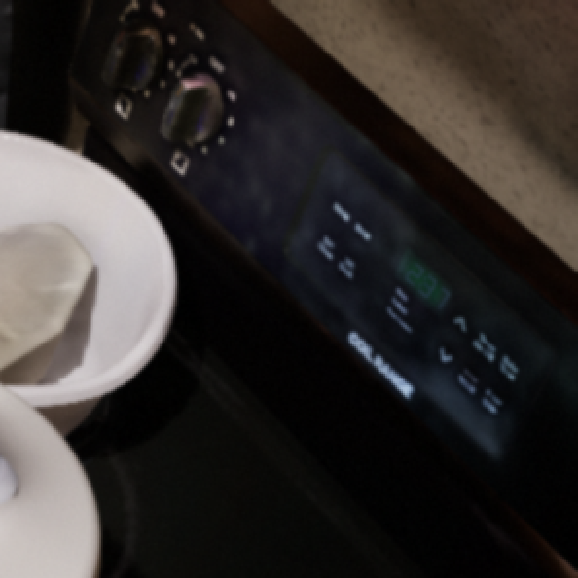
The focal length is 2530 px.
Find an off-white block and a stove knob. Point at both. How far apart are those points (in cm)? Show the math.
Off-white block: at (0, 333), depth ≈ 182.0 cm
Stove knob: at (146, 53), depth ≈ 185.6 cm
Offset in the image plane ≈ 23.1 cm
Depth offset = 185.6 - 182.0 = 3.6 cm
Distance = √(offset in the image plane² + depth offset²) = √(23.1² + 3.6²) = 23.4 cm
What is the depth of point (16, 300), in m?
1.843
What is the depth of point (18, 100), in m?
2.052
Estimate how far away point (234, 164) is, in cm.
182.1
